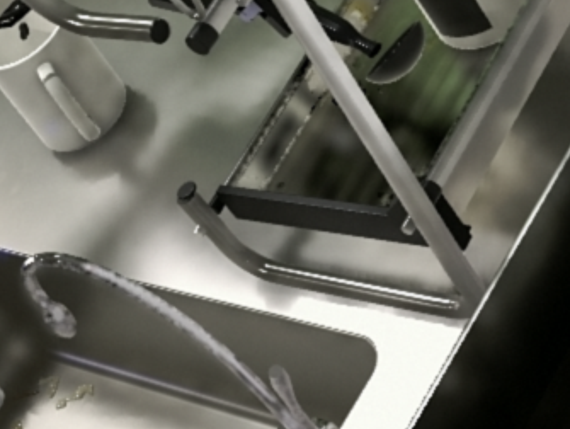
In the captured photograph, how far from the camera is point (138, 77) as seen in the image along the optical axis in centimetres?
167.7

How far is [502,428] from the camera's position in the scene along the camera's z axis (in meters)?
1.208

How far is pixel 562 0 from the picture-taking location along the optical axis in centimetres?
135.2

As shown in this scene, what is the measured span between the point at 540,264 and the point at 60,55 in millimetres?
533

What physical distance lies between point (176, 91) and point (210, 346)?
1.725ft

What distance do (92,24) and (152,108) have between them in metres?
0.395

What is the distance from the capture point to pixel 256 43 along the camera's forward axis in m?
1.624

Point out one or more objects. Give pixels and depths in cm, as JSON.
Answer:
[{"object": "tap lever", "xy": [303, 421], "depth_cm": 116.8}, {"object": "dish rack", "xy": [330, 157], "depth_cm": 141.0}, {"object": "black spoon", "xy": [402, 60], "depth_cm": 132.9}]

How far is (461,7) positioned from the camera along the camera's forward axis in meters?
1.369

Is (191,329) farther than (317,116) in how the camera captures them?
No

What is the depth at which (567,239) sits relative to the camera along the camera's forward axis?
1.231 meters

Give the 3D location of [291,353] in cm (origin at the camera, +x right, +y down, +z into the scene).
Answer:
(0.5, 10.2, 145.2)

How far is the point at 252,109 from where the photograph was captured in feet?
5.151

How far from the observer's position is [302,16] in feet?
3.641

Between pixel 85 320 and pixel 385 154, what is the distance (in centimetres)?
54.3

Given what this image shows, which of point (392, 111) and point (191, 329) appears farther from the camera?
point (392, 111)

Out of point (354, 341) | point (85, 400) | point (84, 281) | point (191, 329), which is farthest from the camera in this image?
point (85, 400)

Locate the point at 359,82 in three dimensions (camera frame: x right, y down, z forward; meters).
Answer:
(0.055, -0.097, 1.448)
